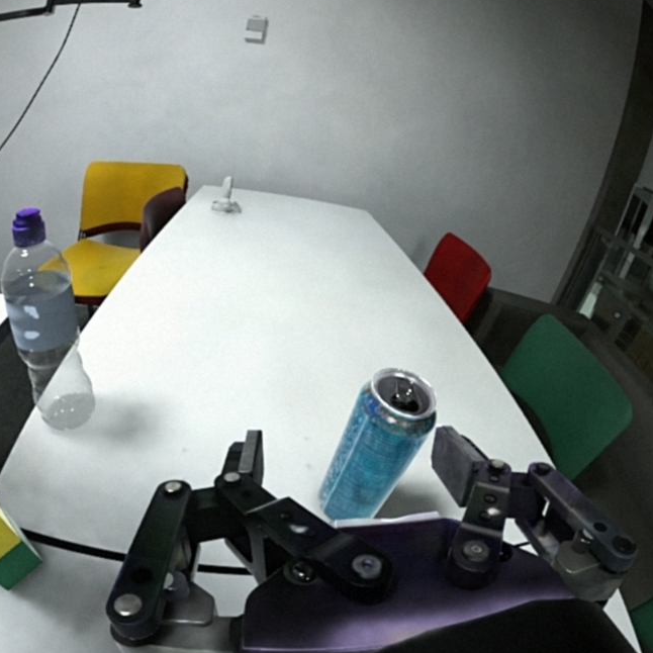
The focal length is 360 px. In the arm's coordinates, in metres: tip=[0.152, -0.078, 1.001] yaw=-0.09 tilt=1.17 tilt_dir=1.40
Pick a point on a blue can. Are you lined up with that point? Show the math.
Blue can: at (382, 445)
Where the gripper would land if lowered straight down: (242, 651)
Error right in the picture: about 0.052 m
Error up in the picture: about 0.053 m
Picture right, in the arm's axes = (cos(yaw), sin(yaw)) = (cos(-0.09), sin(-0.09)) = (0.996, -0.090)
Picture up, in the arm's axes = (-sin(yaw), cos(yaw)) = (0.090, 0.996)
Move = error right * picture right + error up * picture up = 0.052 * (0.996, -0.090) + 0.053 * (0.090, 0.996) = (0.057, 0.048) m
New position = tip + move = (0.152, -0.078) + (0.057, 0.048) = (0.209, -0.030) m
Distance to move = sqrt(0.057^2 + 0.048^2) = 0.075 m
Lined up (within 0.02 m)? 0.075 >= 0.02, so no
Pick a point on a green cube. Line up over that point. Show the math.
Green cube: at (26, 555)
Where the gripper would land if lowered straight down: (242, 651)
Error right in the picture: about -0.227 m
Error up in the picture: about -0.037 m (as if seen from straight overhead; perspective puts the point's pixel above the landing spot)
Picture right, in the arm's axes = (cos(yaw), sin(yaw)) = (cos(-0.09), sin(-0.09)) = (0.996, -0.090)
Picture up, in the arm's axes = (-sin(yaw), cos(yaw)) = (0.090, 0.996)
Move = error right * picture right + error up * picture up = -0.227 * (0.996, -0.090) + (-0.037) * (0.090, 0.996) = (-0.229, -0.016) m
New position = tip + move = (0.152, -0.078) + (-0.229, -0.016) = (-0.077, -0.094) m
Distance to move = sqrt((-0.229)^2 + (-0.016)^2) = 0.230 m
Lined up to begin with (within 0.02 m)? 0.230 >= 0.02, so no
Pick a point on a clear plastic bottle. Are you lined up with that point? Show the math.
Clear plastic bottle: at (30, 277)
Where the gripper would land if lowered straight down: (242, 651)
Error right in the picture: about -0.251 m
Error up in the picture: about 0.131 m
Picture right, in the arm's axes = (cos(yaw), sin(yaw)) = (cos(-0.09), sin(-0.09)) = (0.996, -0.090)
Picture up, in the arm's axes = (-sin(yaw), cos(yaw)) = (0.090, 0.996)
Move = error right * picture right + error up * picture up = -0.251 * (0.996, -0.090) + 0.131 * (0.090, 0.996) = (-0.238, 0.153) m
New position = tip + move = (0.152, -0.078) + (-0.238, 0.153) = (-0.086, 0.075) m
Distance to move = sqrt((-0.238)^2 + 0.153^2) = 0.283 m
Lined up (within 0.02 m)? 0.283 >= 0.02, so no
